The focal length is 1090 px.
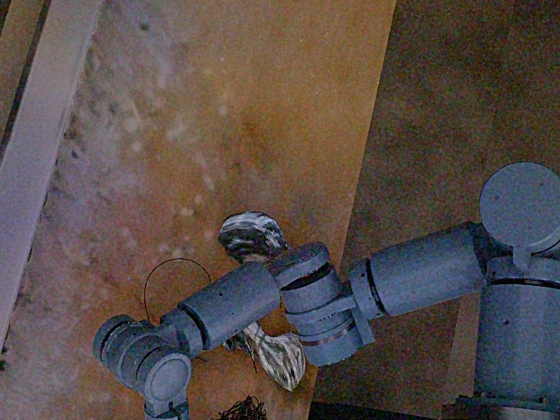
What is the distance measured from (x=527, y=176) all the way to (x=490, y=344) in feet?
0.593

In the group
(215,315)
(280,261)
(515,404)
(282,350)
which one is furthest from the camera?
(282,350)

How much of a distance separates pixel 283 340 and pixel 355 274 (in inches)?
11.36

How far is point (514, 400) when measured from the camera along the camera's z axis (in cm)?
109.4

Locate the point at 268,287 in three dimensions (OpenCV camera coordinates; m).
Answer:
(-0.013, 0.089, 1.258)

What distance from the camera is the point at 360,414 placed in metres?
2.108

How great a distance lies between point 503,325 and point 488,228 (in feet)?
0.336

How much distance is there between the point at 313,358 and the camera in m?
1.325

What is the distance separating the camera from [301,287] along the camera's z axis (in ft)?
4.249

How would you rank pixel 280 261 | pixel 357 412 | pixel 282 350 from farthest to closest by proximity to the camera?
1. pixel 357 412
2. pixel 282 350
3. pixel 280 261

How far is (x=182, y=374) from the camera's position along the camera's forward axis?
1.173 metres

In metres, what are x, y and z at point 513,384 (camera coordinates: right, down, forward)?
(0.238, 0.178, 1.116)

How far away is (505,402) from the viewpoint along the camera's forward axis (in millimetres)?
1097

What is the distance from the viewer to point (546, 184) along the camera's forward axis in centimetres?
113.4

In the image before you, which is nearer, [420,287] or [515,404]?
[515,404]

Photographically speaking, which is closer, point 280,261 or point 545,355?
point 545,355

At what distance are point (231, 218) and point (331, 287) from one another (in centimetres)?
32.2

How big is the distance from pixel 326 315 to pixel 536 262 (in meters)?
0.271

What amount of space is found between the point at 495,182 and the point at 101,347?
18.32 inches

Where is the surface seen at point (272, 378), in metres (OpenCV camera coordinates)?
(-0.010, 0.241, 1.563)

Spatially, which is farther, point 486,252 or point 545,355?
point 486,252

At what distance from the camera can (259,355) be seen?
1551 millimetres

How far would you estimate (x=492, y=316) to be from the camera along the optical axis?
1.152m
